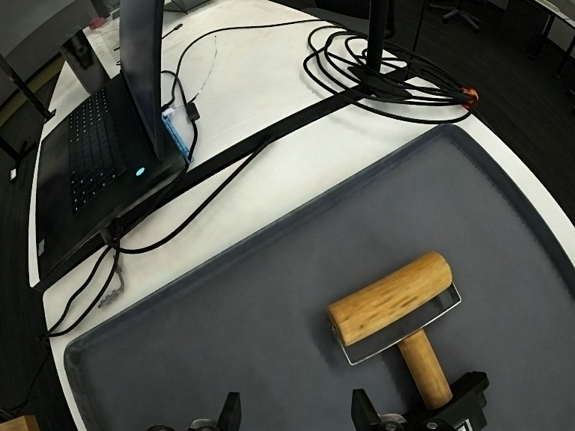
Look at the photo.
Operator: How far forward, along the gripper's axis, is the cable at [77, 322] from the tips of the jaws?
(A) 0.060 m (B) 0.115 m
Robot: (B) 0.115 m
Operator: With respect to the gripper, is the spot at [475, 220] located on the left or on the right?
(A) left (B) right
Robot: (B) right
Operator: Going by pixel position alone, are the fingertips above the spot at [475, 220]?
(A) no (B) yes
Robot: (A) no
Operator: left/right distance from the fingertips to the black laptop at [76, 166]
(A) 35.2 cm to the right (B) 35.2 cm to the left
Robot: (B) 35.2 cm to the left
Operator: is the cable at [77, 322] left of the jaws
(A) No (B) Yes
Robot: (B) Yes
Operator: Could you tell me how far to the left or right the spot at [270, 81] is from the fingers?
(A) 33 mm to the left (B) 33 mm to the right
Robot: (A) 33 mm to the left
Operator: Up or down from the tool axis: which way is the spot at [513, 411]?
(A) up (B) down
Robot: (B) down
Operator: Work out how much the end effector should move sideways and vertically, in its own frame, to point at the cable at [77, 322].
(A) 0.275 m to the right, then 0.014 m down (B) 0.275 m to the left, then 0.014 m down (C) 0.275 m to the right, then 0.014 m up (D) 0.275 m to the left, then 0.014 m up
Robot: (B) 0.275 m to the left, then 0.014 m down
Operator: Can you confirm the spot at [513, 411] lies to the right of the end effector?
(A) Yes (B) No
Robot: (A) Yes
